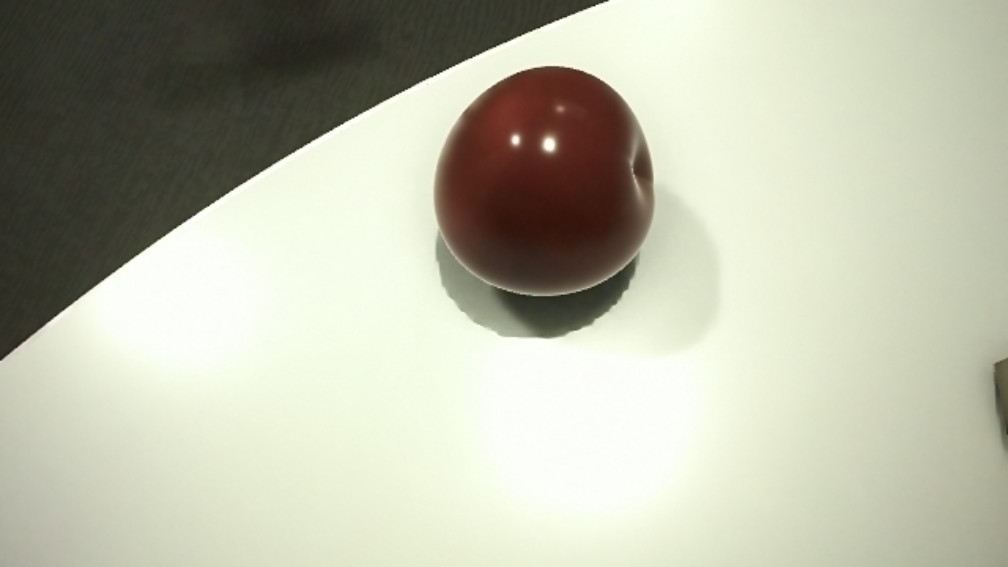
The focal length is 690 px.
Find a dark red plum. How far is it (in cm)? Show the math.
Position in the image: (534, 148)
Opposite edges: (544, 66), (544, 295)
Span in pixels = 295 - 66 = 229 px
Actual span ~ 5.1 cm
Depth = focal length * actual span / span in pixels = 690 * 5.1 / 229 = 15.4 cm
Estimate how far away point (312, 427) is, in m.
0.172
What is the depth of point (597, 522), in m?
0.161
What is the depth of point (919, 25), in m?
0.209
